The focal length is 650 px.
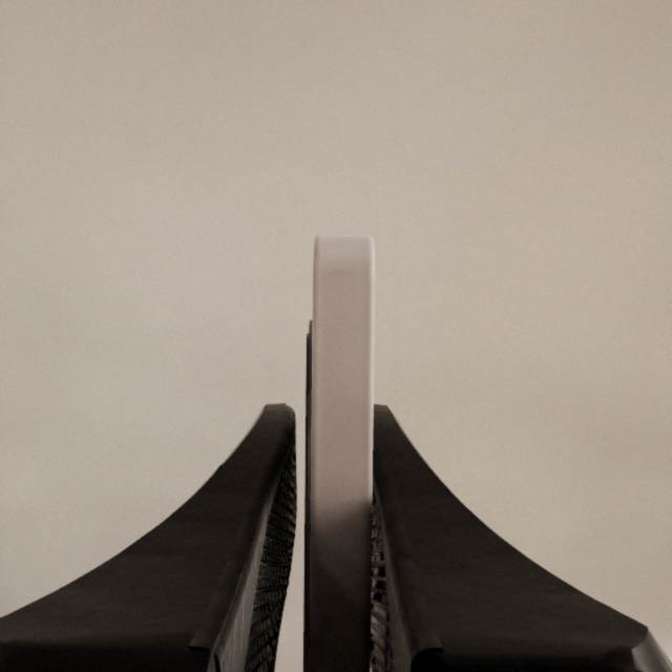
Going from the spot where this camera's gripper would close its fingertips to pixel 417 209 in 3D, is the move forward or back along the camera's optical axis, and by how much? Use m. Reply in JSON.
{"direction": "forward", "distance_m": 0.270}

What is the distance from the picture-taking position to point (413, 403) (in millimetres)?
477

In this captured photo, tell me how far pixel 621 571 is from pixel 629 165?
0.40m

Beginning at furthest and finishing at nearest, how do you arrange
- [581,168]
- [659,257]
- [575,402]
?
[575,402] → [659,257] → [581,168]

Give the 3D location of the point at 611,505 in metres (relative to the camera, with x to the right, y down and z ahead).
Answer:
(0.235, 0.145, 0.551)

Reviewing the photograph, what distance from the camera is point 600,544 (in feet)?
1.90

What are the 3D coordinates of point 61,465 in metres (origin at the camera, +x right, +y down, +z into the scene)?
(-0.211, 0.100, 0.496)

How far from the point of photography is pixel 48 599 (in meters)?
0.06

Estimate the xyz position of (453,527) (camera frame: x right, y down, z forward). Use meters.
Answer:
(0.014, 0.023, 0.076)

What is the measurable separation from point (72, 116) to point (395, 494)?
0.34 meters

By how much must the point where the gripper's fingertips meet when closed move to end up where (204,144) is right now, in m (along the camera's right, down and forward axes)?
(-0.072, -0.128, 0.242)

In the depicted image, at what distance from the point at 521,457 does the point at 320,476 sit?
1.509ft

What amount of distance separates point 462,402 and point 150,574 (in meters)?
0.43

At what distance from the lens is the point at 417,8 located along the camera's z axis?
32.9 centimetres

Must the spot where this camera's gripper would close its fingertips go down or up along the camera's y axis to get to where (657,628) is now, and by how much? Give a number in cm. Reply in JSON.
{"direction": "down", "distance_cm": 27.8}

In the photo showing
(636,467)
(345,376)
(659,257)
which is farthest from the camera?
(636,467)

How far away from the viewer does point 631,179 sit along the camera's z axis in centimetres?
38.6

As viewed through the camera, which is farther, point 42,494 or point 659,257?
point 42,494

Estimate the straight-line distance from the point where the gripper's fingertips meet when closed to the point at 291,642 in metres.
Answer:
0.60

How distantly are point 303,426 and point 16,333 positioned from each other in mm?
208

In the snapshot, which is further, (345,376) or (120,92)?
(120,92)

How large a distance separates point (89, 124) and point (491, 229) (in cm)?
24.1

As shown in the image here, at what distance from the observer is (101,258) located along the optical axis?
0.40m

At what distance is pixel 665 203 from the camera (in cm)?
39.5

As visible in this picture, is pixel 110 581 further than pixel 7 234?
No

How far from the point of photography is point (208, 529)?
0.07 metres

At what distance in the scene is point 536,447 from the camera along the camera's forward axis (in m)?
0.51
